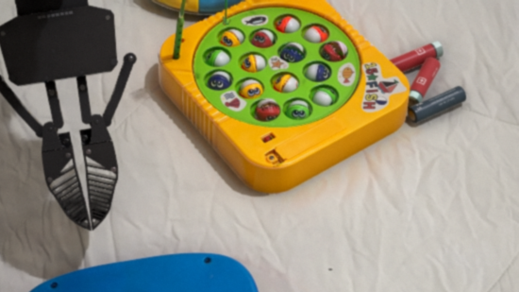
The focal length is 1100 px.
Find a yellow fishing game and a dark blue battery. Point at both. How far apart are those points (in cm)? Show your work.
Yellow fishing game: pixel (362, 123), depth ≈ 86.6 cm
Dark blue battery: pixel (434, 103), depth ≈ 89.8 cm
Gap across the image ≈ 6.5 cm
Depth gap = 89.8 - 86.6 = 3.2 cm
Total distance = sqrt(gap across the image^2 + depth gap^2) = sqrt(6.5^2 + 3.2^2) = 7.2 cm
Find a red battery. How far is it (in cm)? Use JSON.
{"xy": [429, 51], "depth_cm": 93.4}
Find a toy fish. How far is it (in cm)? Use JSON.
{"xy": [314, 74], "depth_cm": 89.9}
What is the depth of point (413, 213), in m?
0.851
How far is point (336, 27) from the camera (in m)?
0.931
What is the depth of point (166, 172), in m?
0.882
